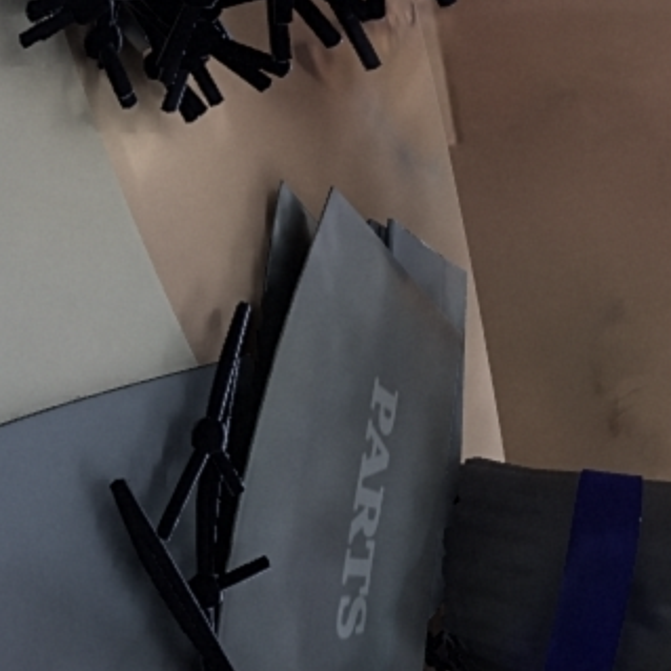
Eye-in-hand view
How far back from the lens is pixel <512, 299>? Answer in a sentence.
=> The depth is 39.4 cm.
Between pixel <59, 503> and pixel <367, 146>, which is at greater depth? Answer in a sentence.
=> Pixel <367, 146> sits farther back.
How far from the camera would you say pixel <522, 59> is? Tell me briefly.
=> Roughly 31.6 cm.
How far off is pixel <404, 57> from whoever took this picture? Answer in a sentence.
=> The camera is 30.0 cm from pixel <404, 57>.
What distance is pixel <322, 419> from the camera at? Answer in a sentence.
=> Pixel <322, 419> sits about 17.0 cm away.
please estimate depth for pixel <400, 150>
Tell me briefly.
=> Maybe 28.8 cm.
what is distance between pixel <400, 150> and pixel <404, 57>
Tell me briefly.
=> Roughly 6.3 cm in a straight line.
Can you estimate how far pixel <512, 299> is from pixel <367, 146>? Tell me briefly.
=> Roughly 18.9 cm.
